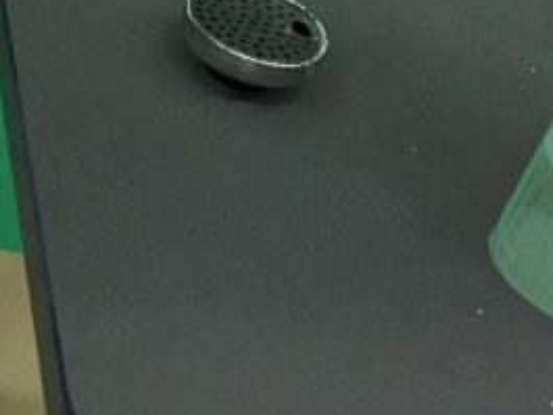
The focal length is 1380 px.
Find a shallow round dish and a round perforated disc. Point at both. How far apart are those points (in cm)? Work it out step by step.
Shallow round dish: at (238, 65), depth ≈ 79.4 cm
Round perforated disc: at (253, 34), depth ≈ 81.9 cm
Offset across the image ≈ 2.1 cm
Depth offset = 81.9 − 79.4 = 2.5 cm
Straight-line distance = √(offset across the image² + depth offset²) = √(2.1² + 2.5²) = 3.3 cm
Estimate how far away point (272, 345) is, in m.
0.659
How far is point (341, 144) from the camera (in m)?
0.819
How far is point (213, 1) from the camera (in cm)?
83.6
